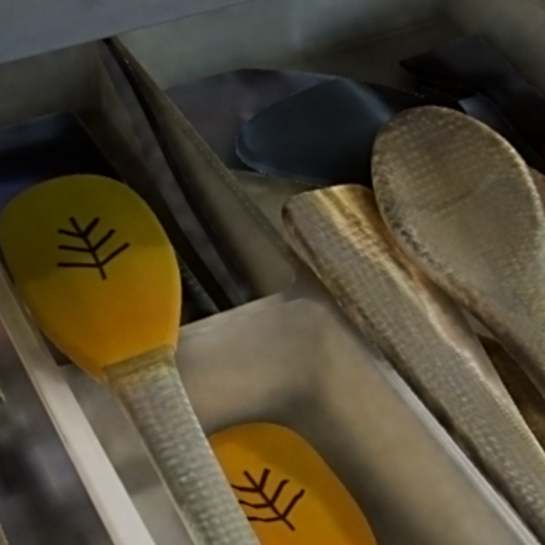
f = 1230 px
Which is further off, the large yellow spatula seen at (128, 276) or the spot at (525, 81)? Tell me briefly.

Farther: the spot at (525, 81)

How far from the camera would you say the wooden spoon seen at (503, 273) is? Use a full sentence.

The camera is 15.9 in from the wooden spoon seen at (503, 273).

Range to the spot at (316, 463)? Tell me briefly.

That's 15.7 in.

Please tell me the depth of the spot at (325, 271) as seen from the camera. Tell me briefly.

It's 15.7 in away.

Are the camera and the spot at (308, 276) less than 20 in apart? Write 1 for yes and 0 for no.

1

